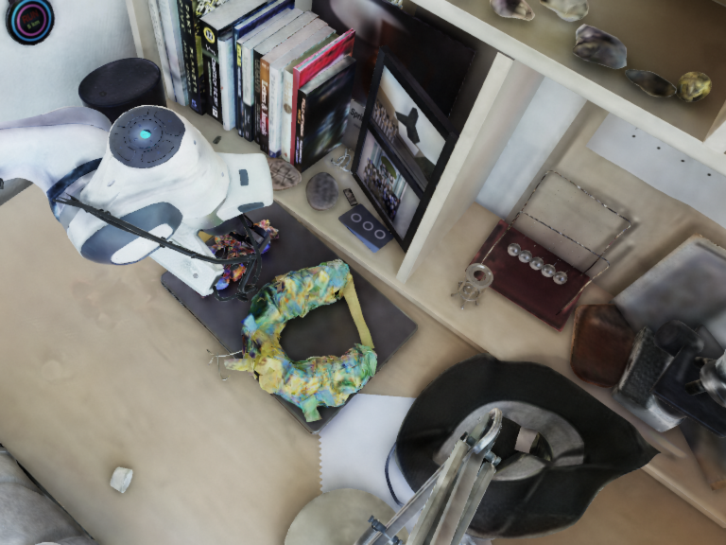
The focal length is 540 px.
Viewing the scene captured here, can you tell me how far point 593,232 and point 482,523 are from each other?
1.615ft

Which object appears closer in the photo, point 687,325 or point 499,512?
point 499,512

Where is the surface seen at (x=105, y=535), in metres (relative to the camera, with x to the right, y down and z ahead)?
(-0.334, 0.340, 0.678)

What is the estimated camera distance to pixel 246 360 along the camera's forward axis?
787 mm

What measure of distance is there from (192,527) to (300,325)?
321mm

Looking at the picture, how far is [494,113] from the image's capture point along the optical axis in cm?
63.8

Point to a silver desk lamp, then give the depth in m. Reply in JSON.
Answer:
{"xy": [457, 492], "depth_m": 0.379}

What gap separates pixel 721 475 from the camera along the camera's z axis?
0.831 metres

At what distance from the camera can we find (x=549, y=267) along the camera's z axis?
3.073ft

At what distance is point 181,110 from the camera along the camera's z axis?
103.7 cm

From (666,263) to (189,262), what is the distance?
0.693 meters

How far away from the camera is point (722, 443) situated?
83.1cm

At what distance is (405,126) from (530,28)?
0.968 ft

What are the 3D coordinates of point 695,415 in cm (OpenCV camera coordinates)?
(44.6, 19.4, 77.2)

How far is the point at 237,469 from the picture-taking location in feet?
2.453

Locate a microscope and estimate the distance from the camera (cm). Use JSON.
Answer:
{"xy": [709, 397], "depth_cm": 79.0}

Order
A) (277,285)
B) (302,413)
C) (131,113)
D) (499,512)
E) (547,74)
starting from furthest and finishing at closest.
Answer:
(277,285), (302,413), (499,512), (547,74), (131,113)

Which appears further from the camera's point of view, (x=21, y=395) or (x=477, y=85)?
(x=477, y=85)

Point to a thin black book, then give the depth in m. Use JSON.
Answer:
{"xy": [331, 104], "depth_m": 0.929}

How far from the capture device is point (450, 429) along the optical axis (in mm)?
817
